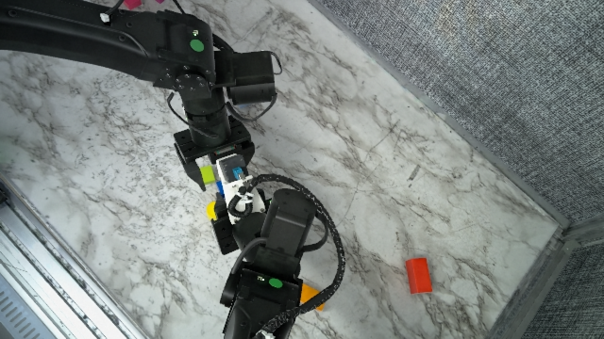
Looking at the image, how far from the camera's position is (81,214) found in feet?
2.308

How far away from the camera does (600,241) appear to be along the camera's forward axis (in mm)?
835

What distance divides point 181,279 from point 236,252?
10.0 cm

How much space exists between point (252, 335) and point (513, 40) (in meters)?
0.670

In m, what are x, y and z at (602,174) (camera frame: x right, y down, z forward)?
(0.564, 0.010, 0.779)

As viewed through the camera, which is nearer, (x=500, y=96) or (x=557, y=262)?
(x=500, y=96)

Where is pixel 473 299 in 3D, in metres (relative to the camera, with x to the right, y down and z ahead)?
(0.318, 0.243, 0.771)

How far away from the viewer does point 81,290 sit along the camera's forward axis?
26.05 inches

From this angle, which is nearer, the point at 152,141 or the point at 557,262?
the point at 152,141

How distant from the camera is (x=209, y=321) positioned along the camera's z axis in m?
0.678

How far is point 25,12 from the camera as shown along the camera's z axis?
1.232ft

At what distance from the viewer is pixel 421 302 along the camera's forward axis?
0.752 meters

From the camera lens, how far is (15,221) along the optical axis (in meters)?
0.681

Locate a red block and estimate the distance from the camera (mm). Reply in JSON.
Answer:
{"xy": [422, 279], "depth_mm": 737}

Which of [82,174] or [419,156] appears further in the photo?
[419,156]

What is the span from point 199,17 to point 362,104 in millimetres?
399

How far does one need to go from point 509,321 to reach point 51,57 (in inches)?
39.58

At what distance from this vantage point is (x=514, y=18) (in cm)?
70.8
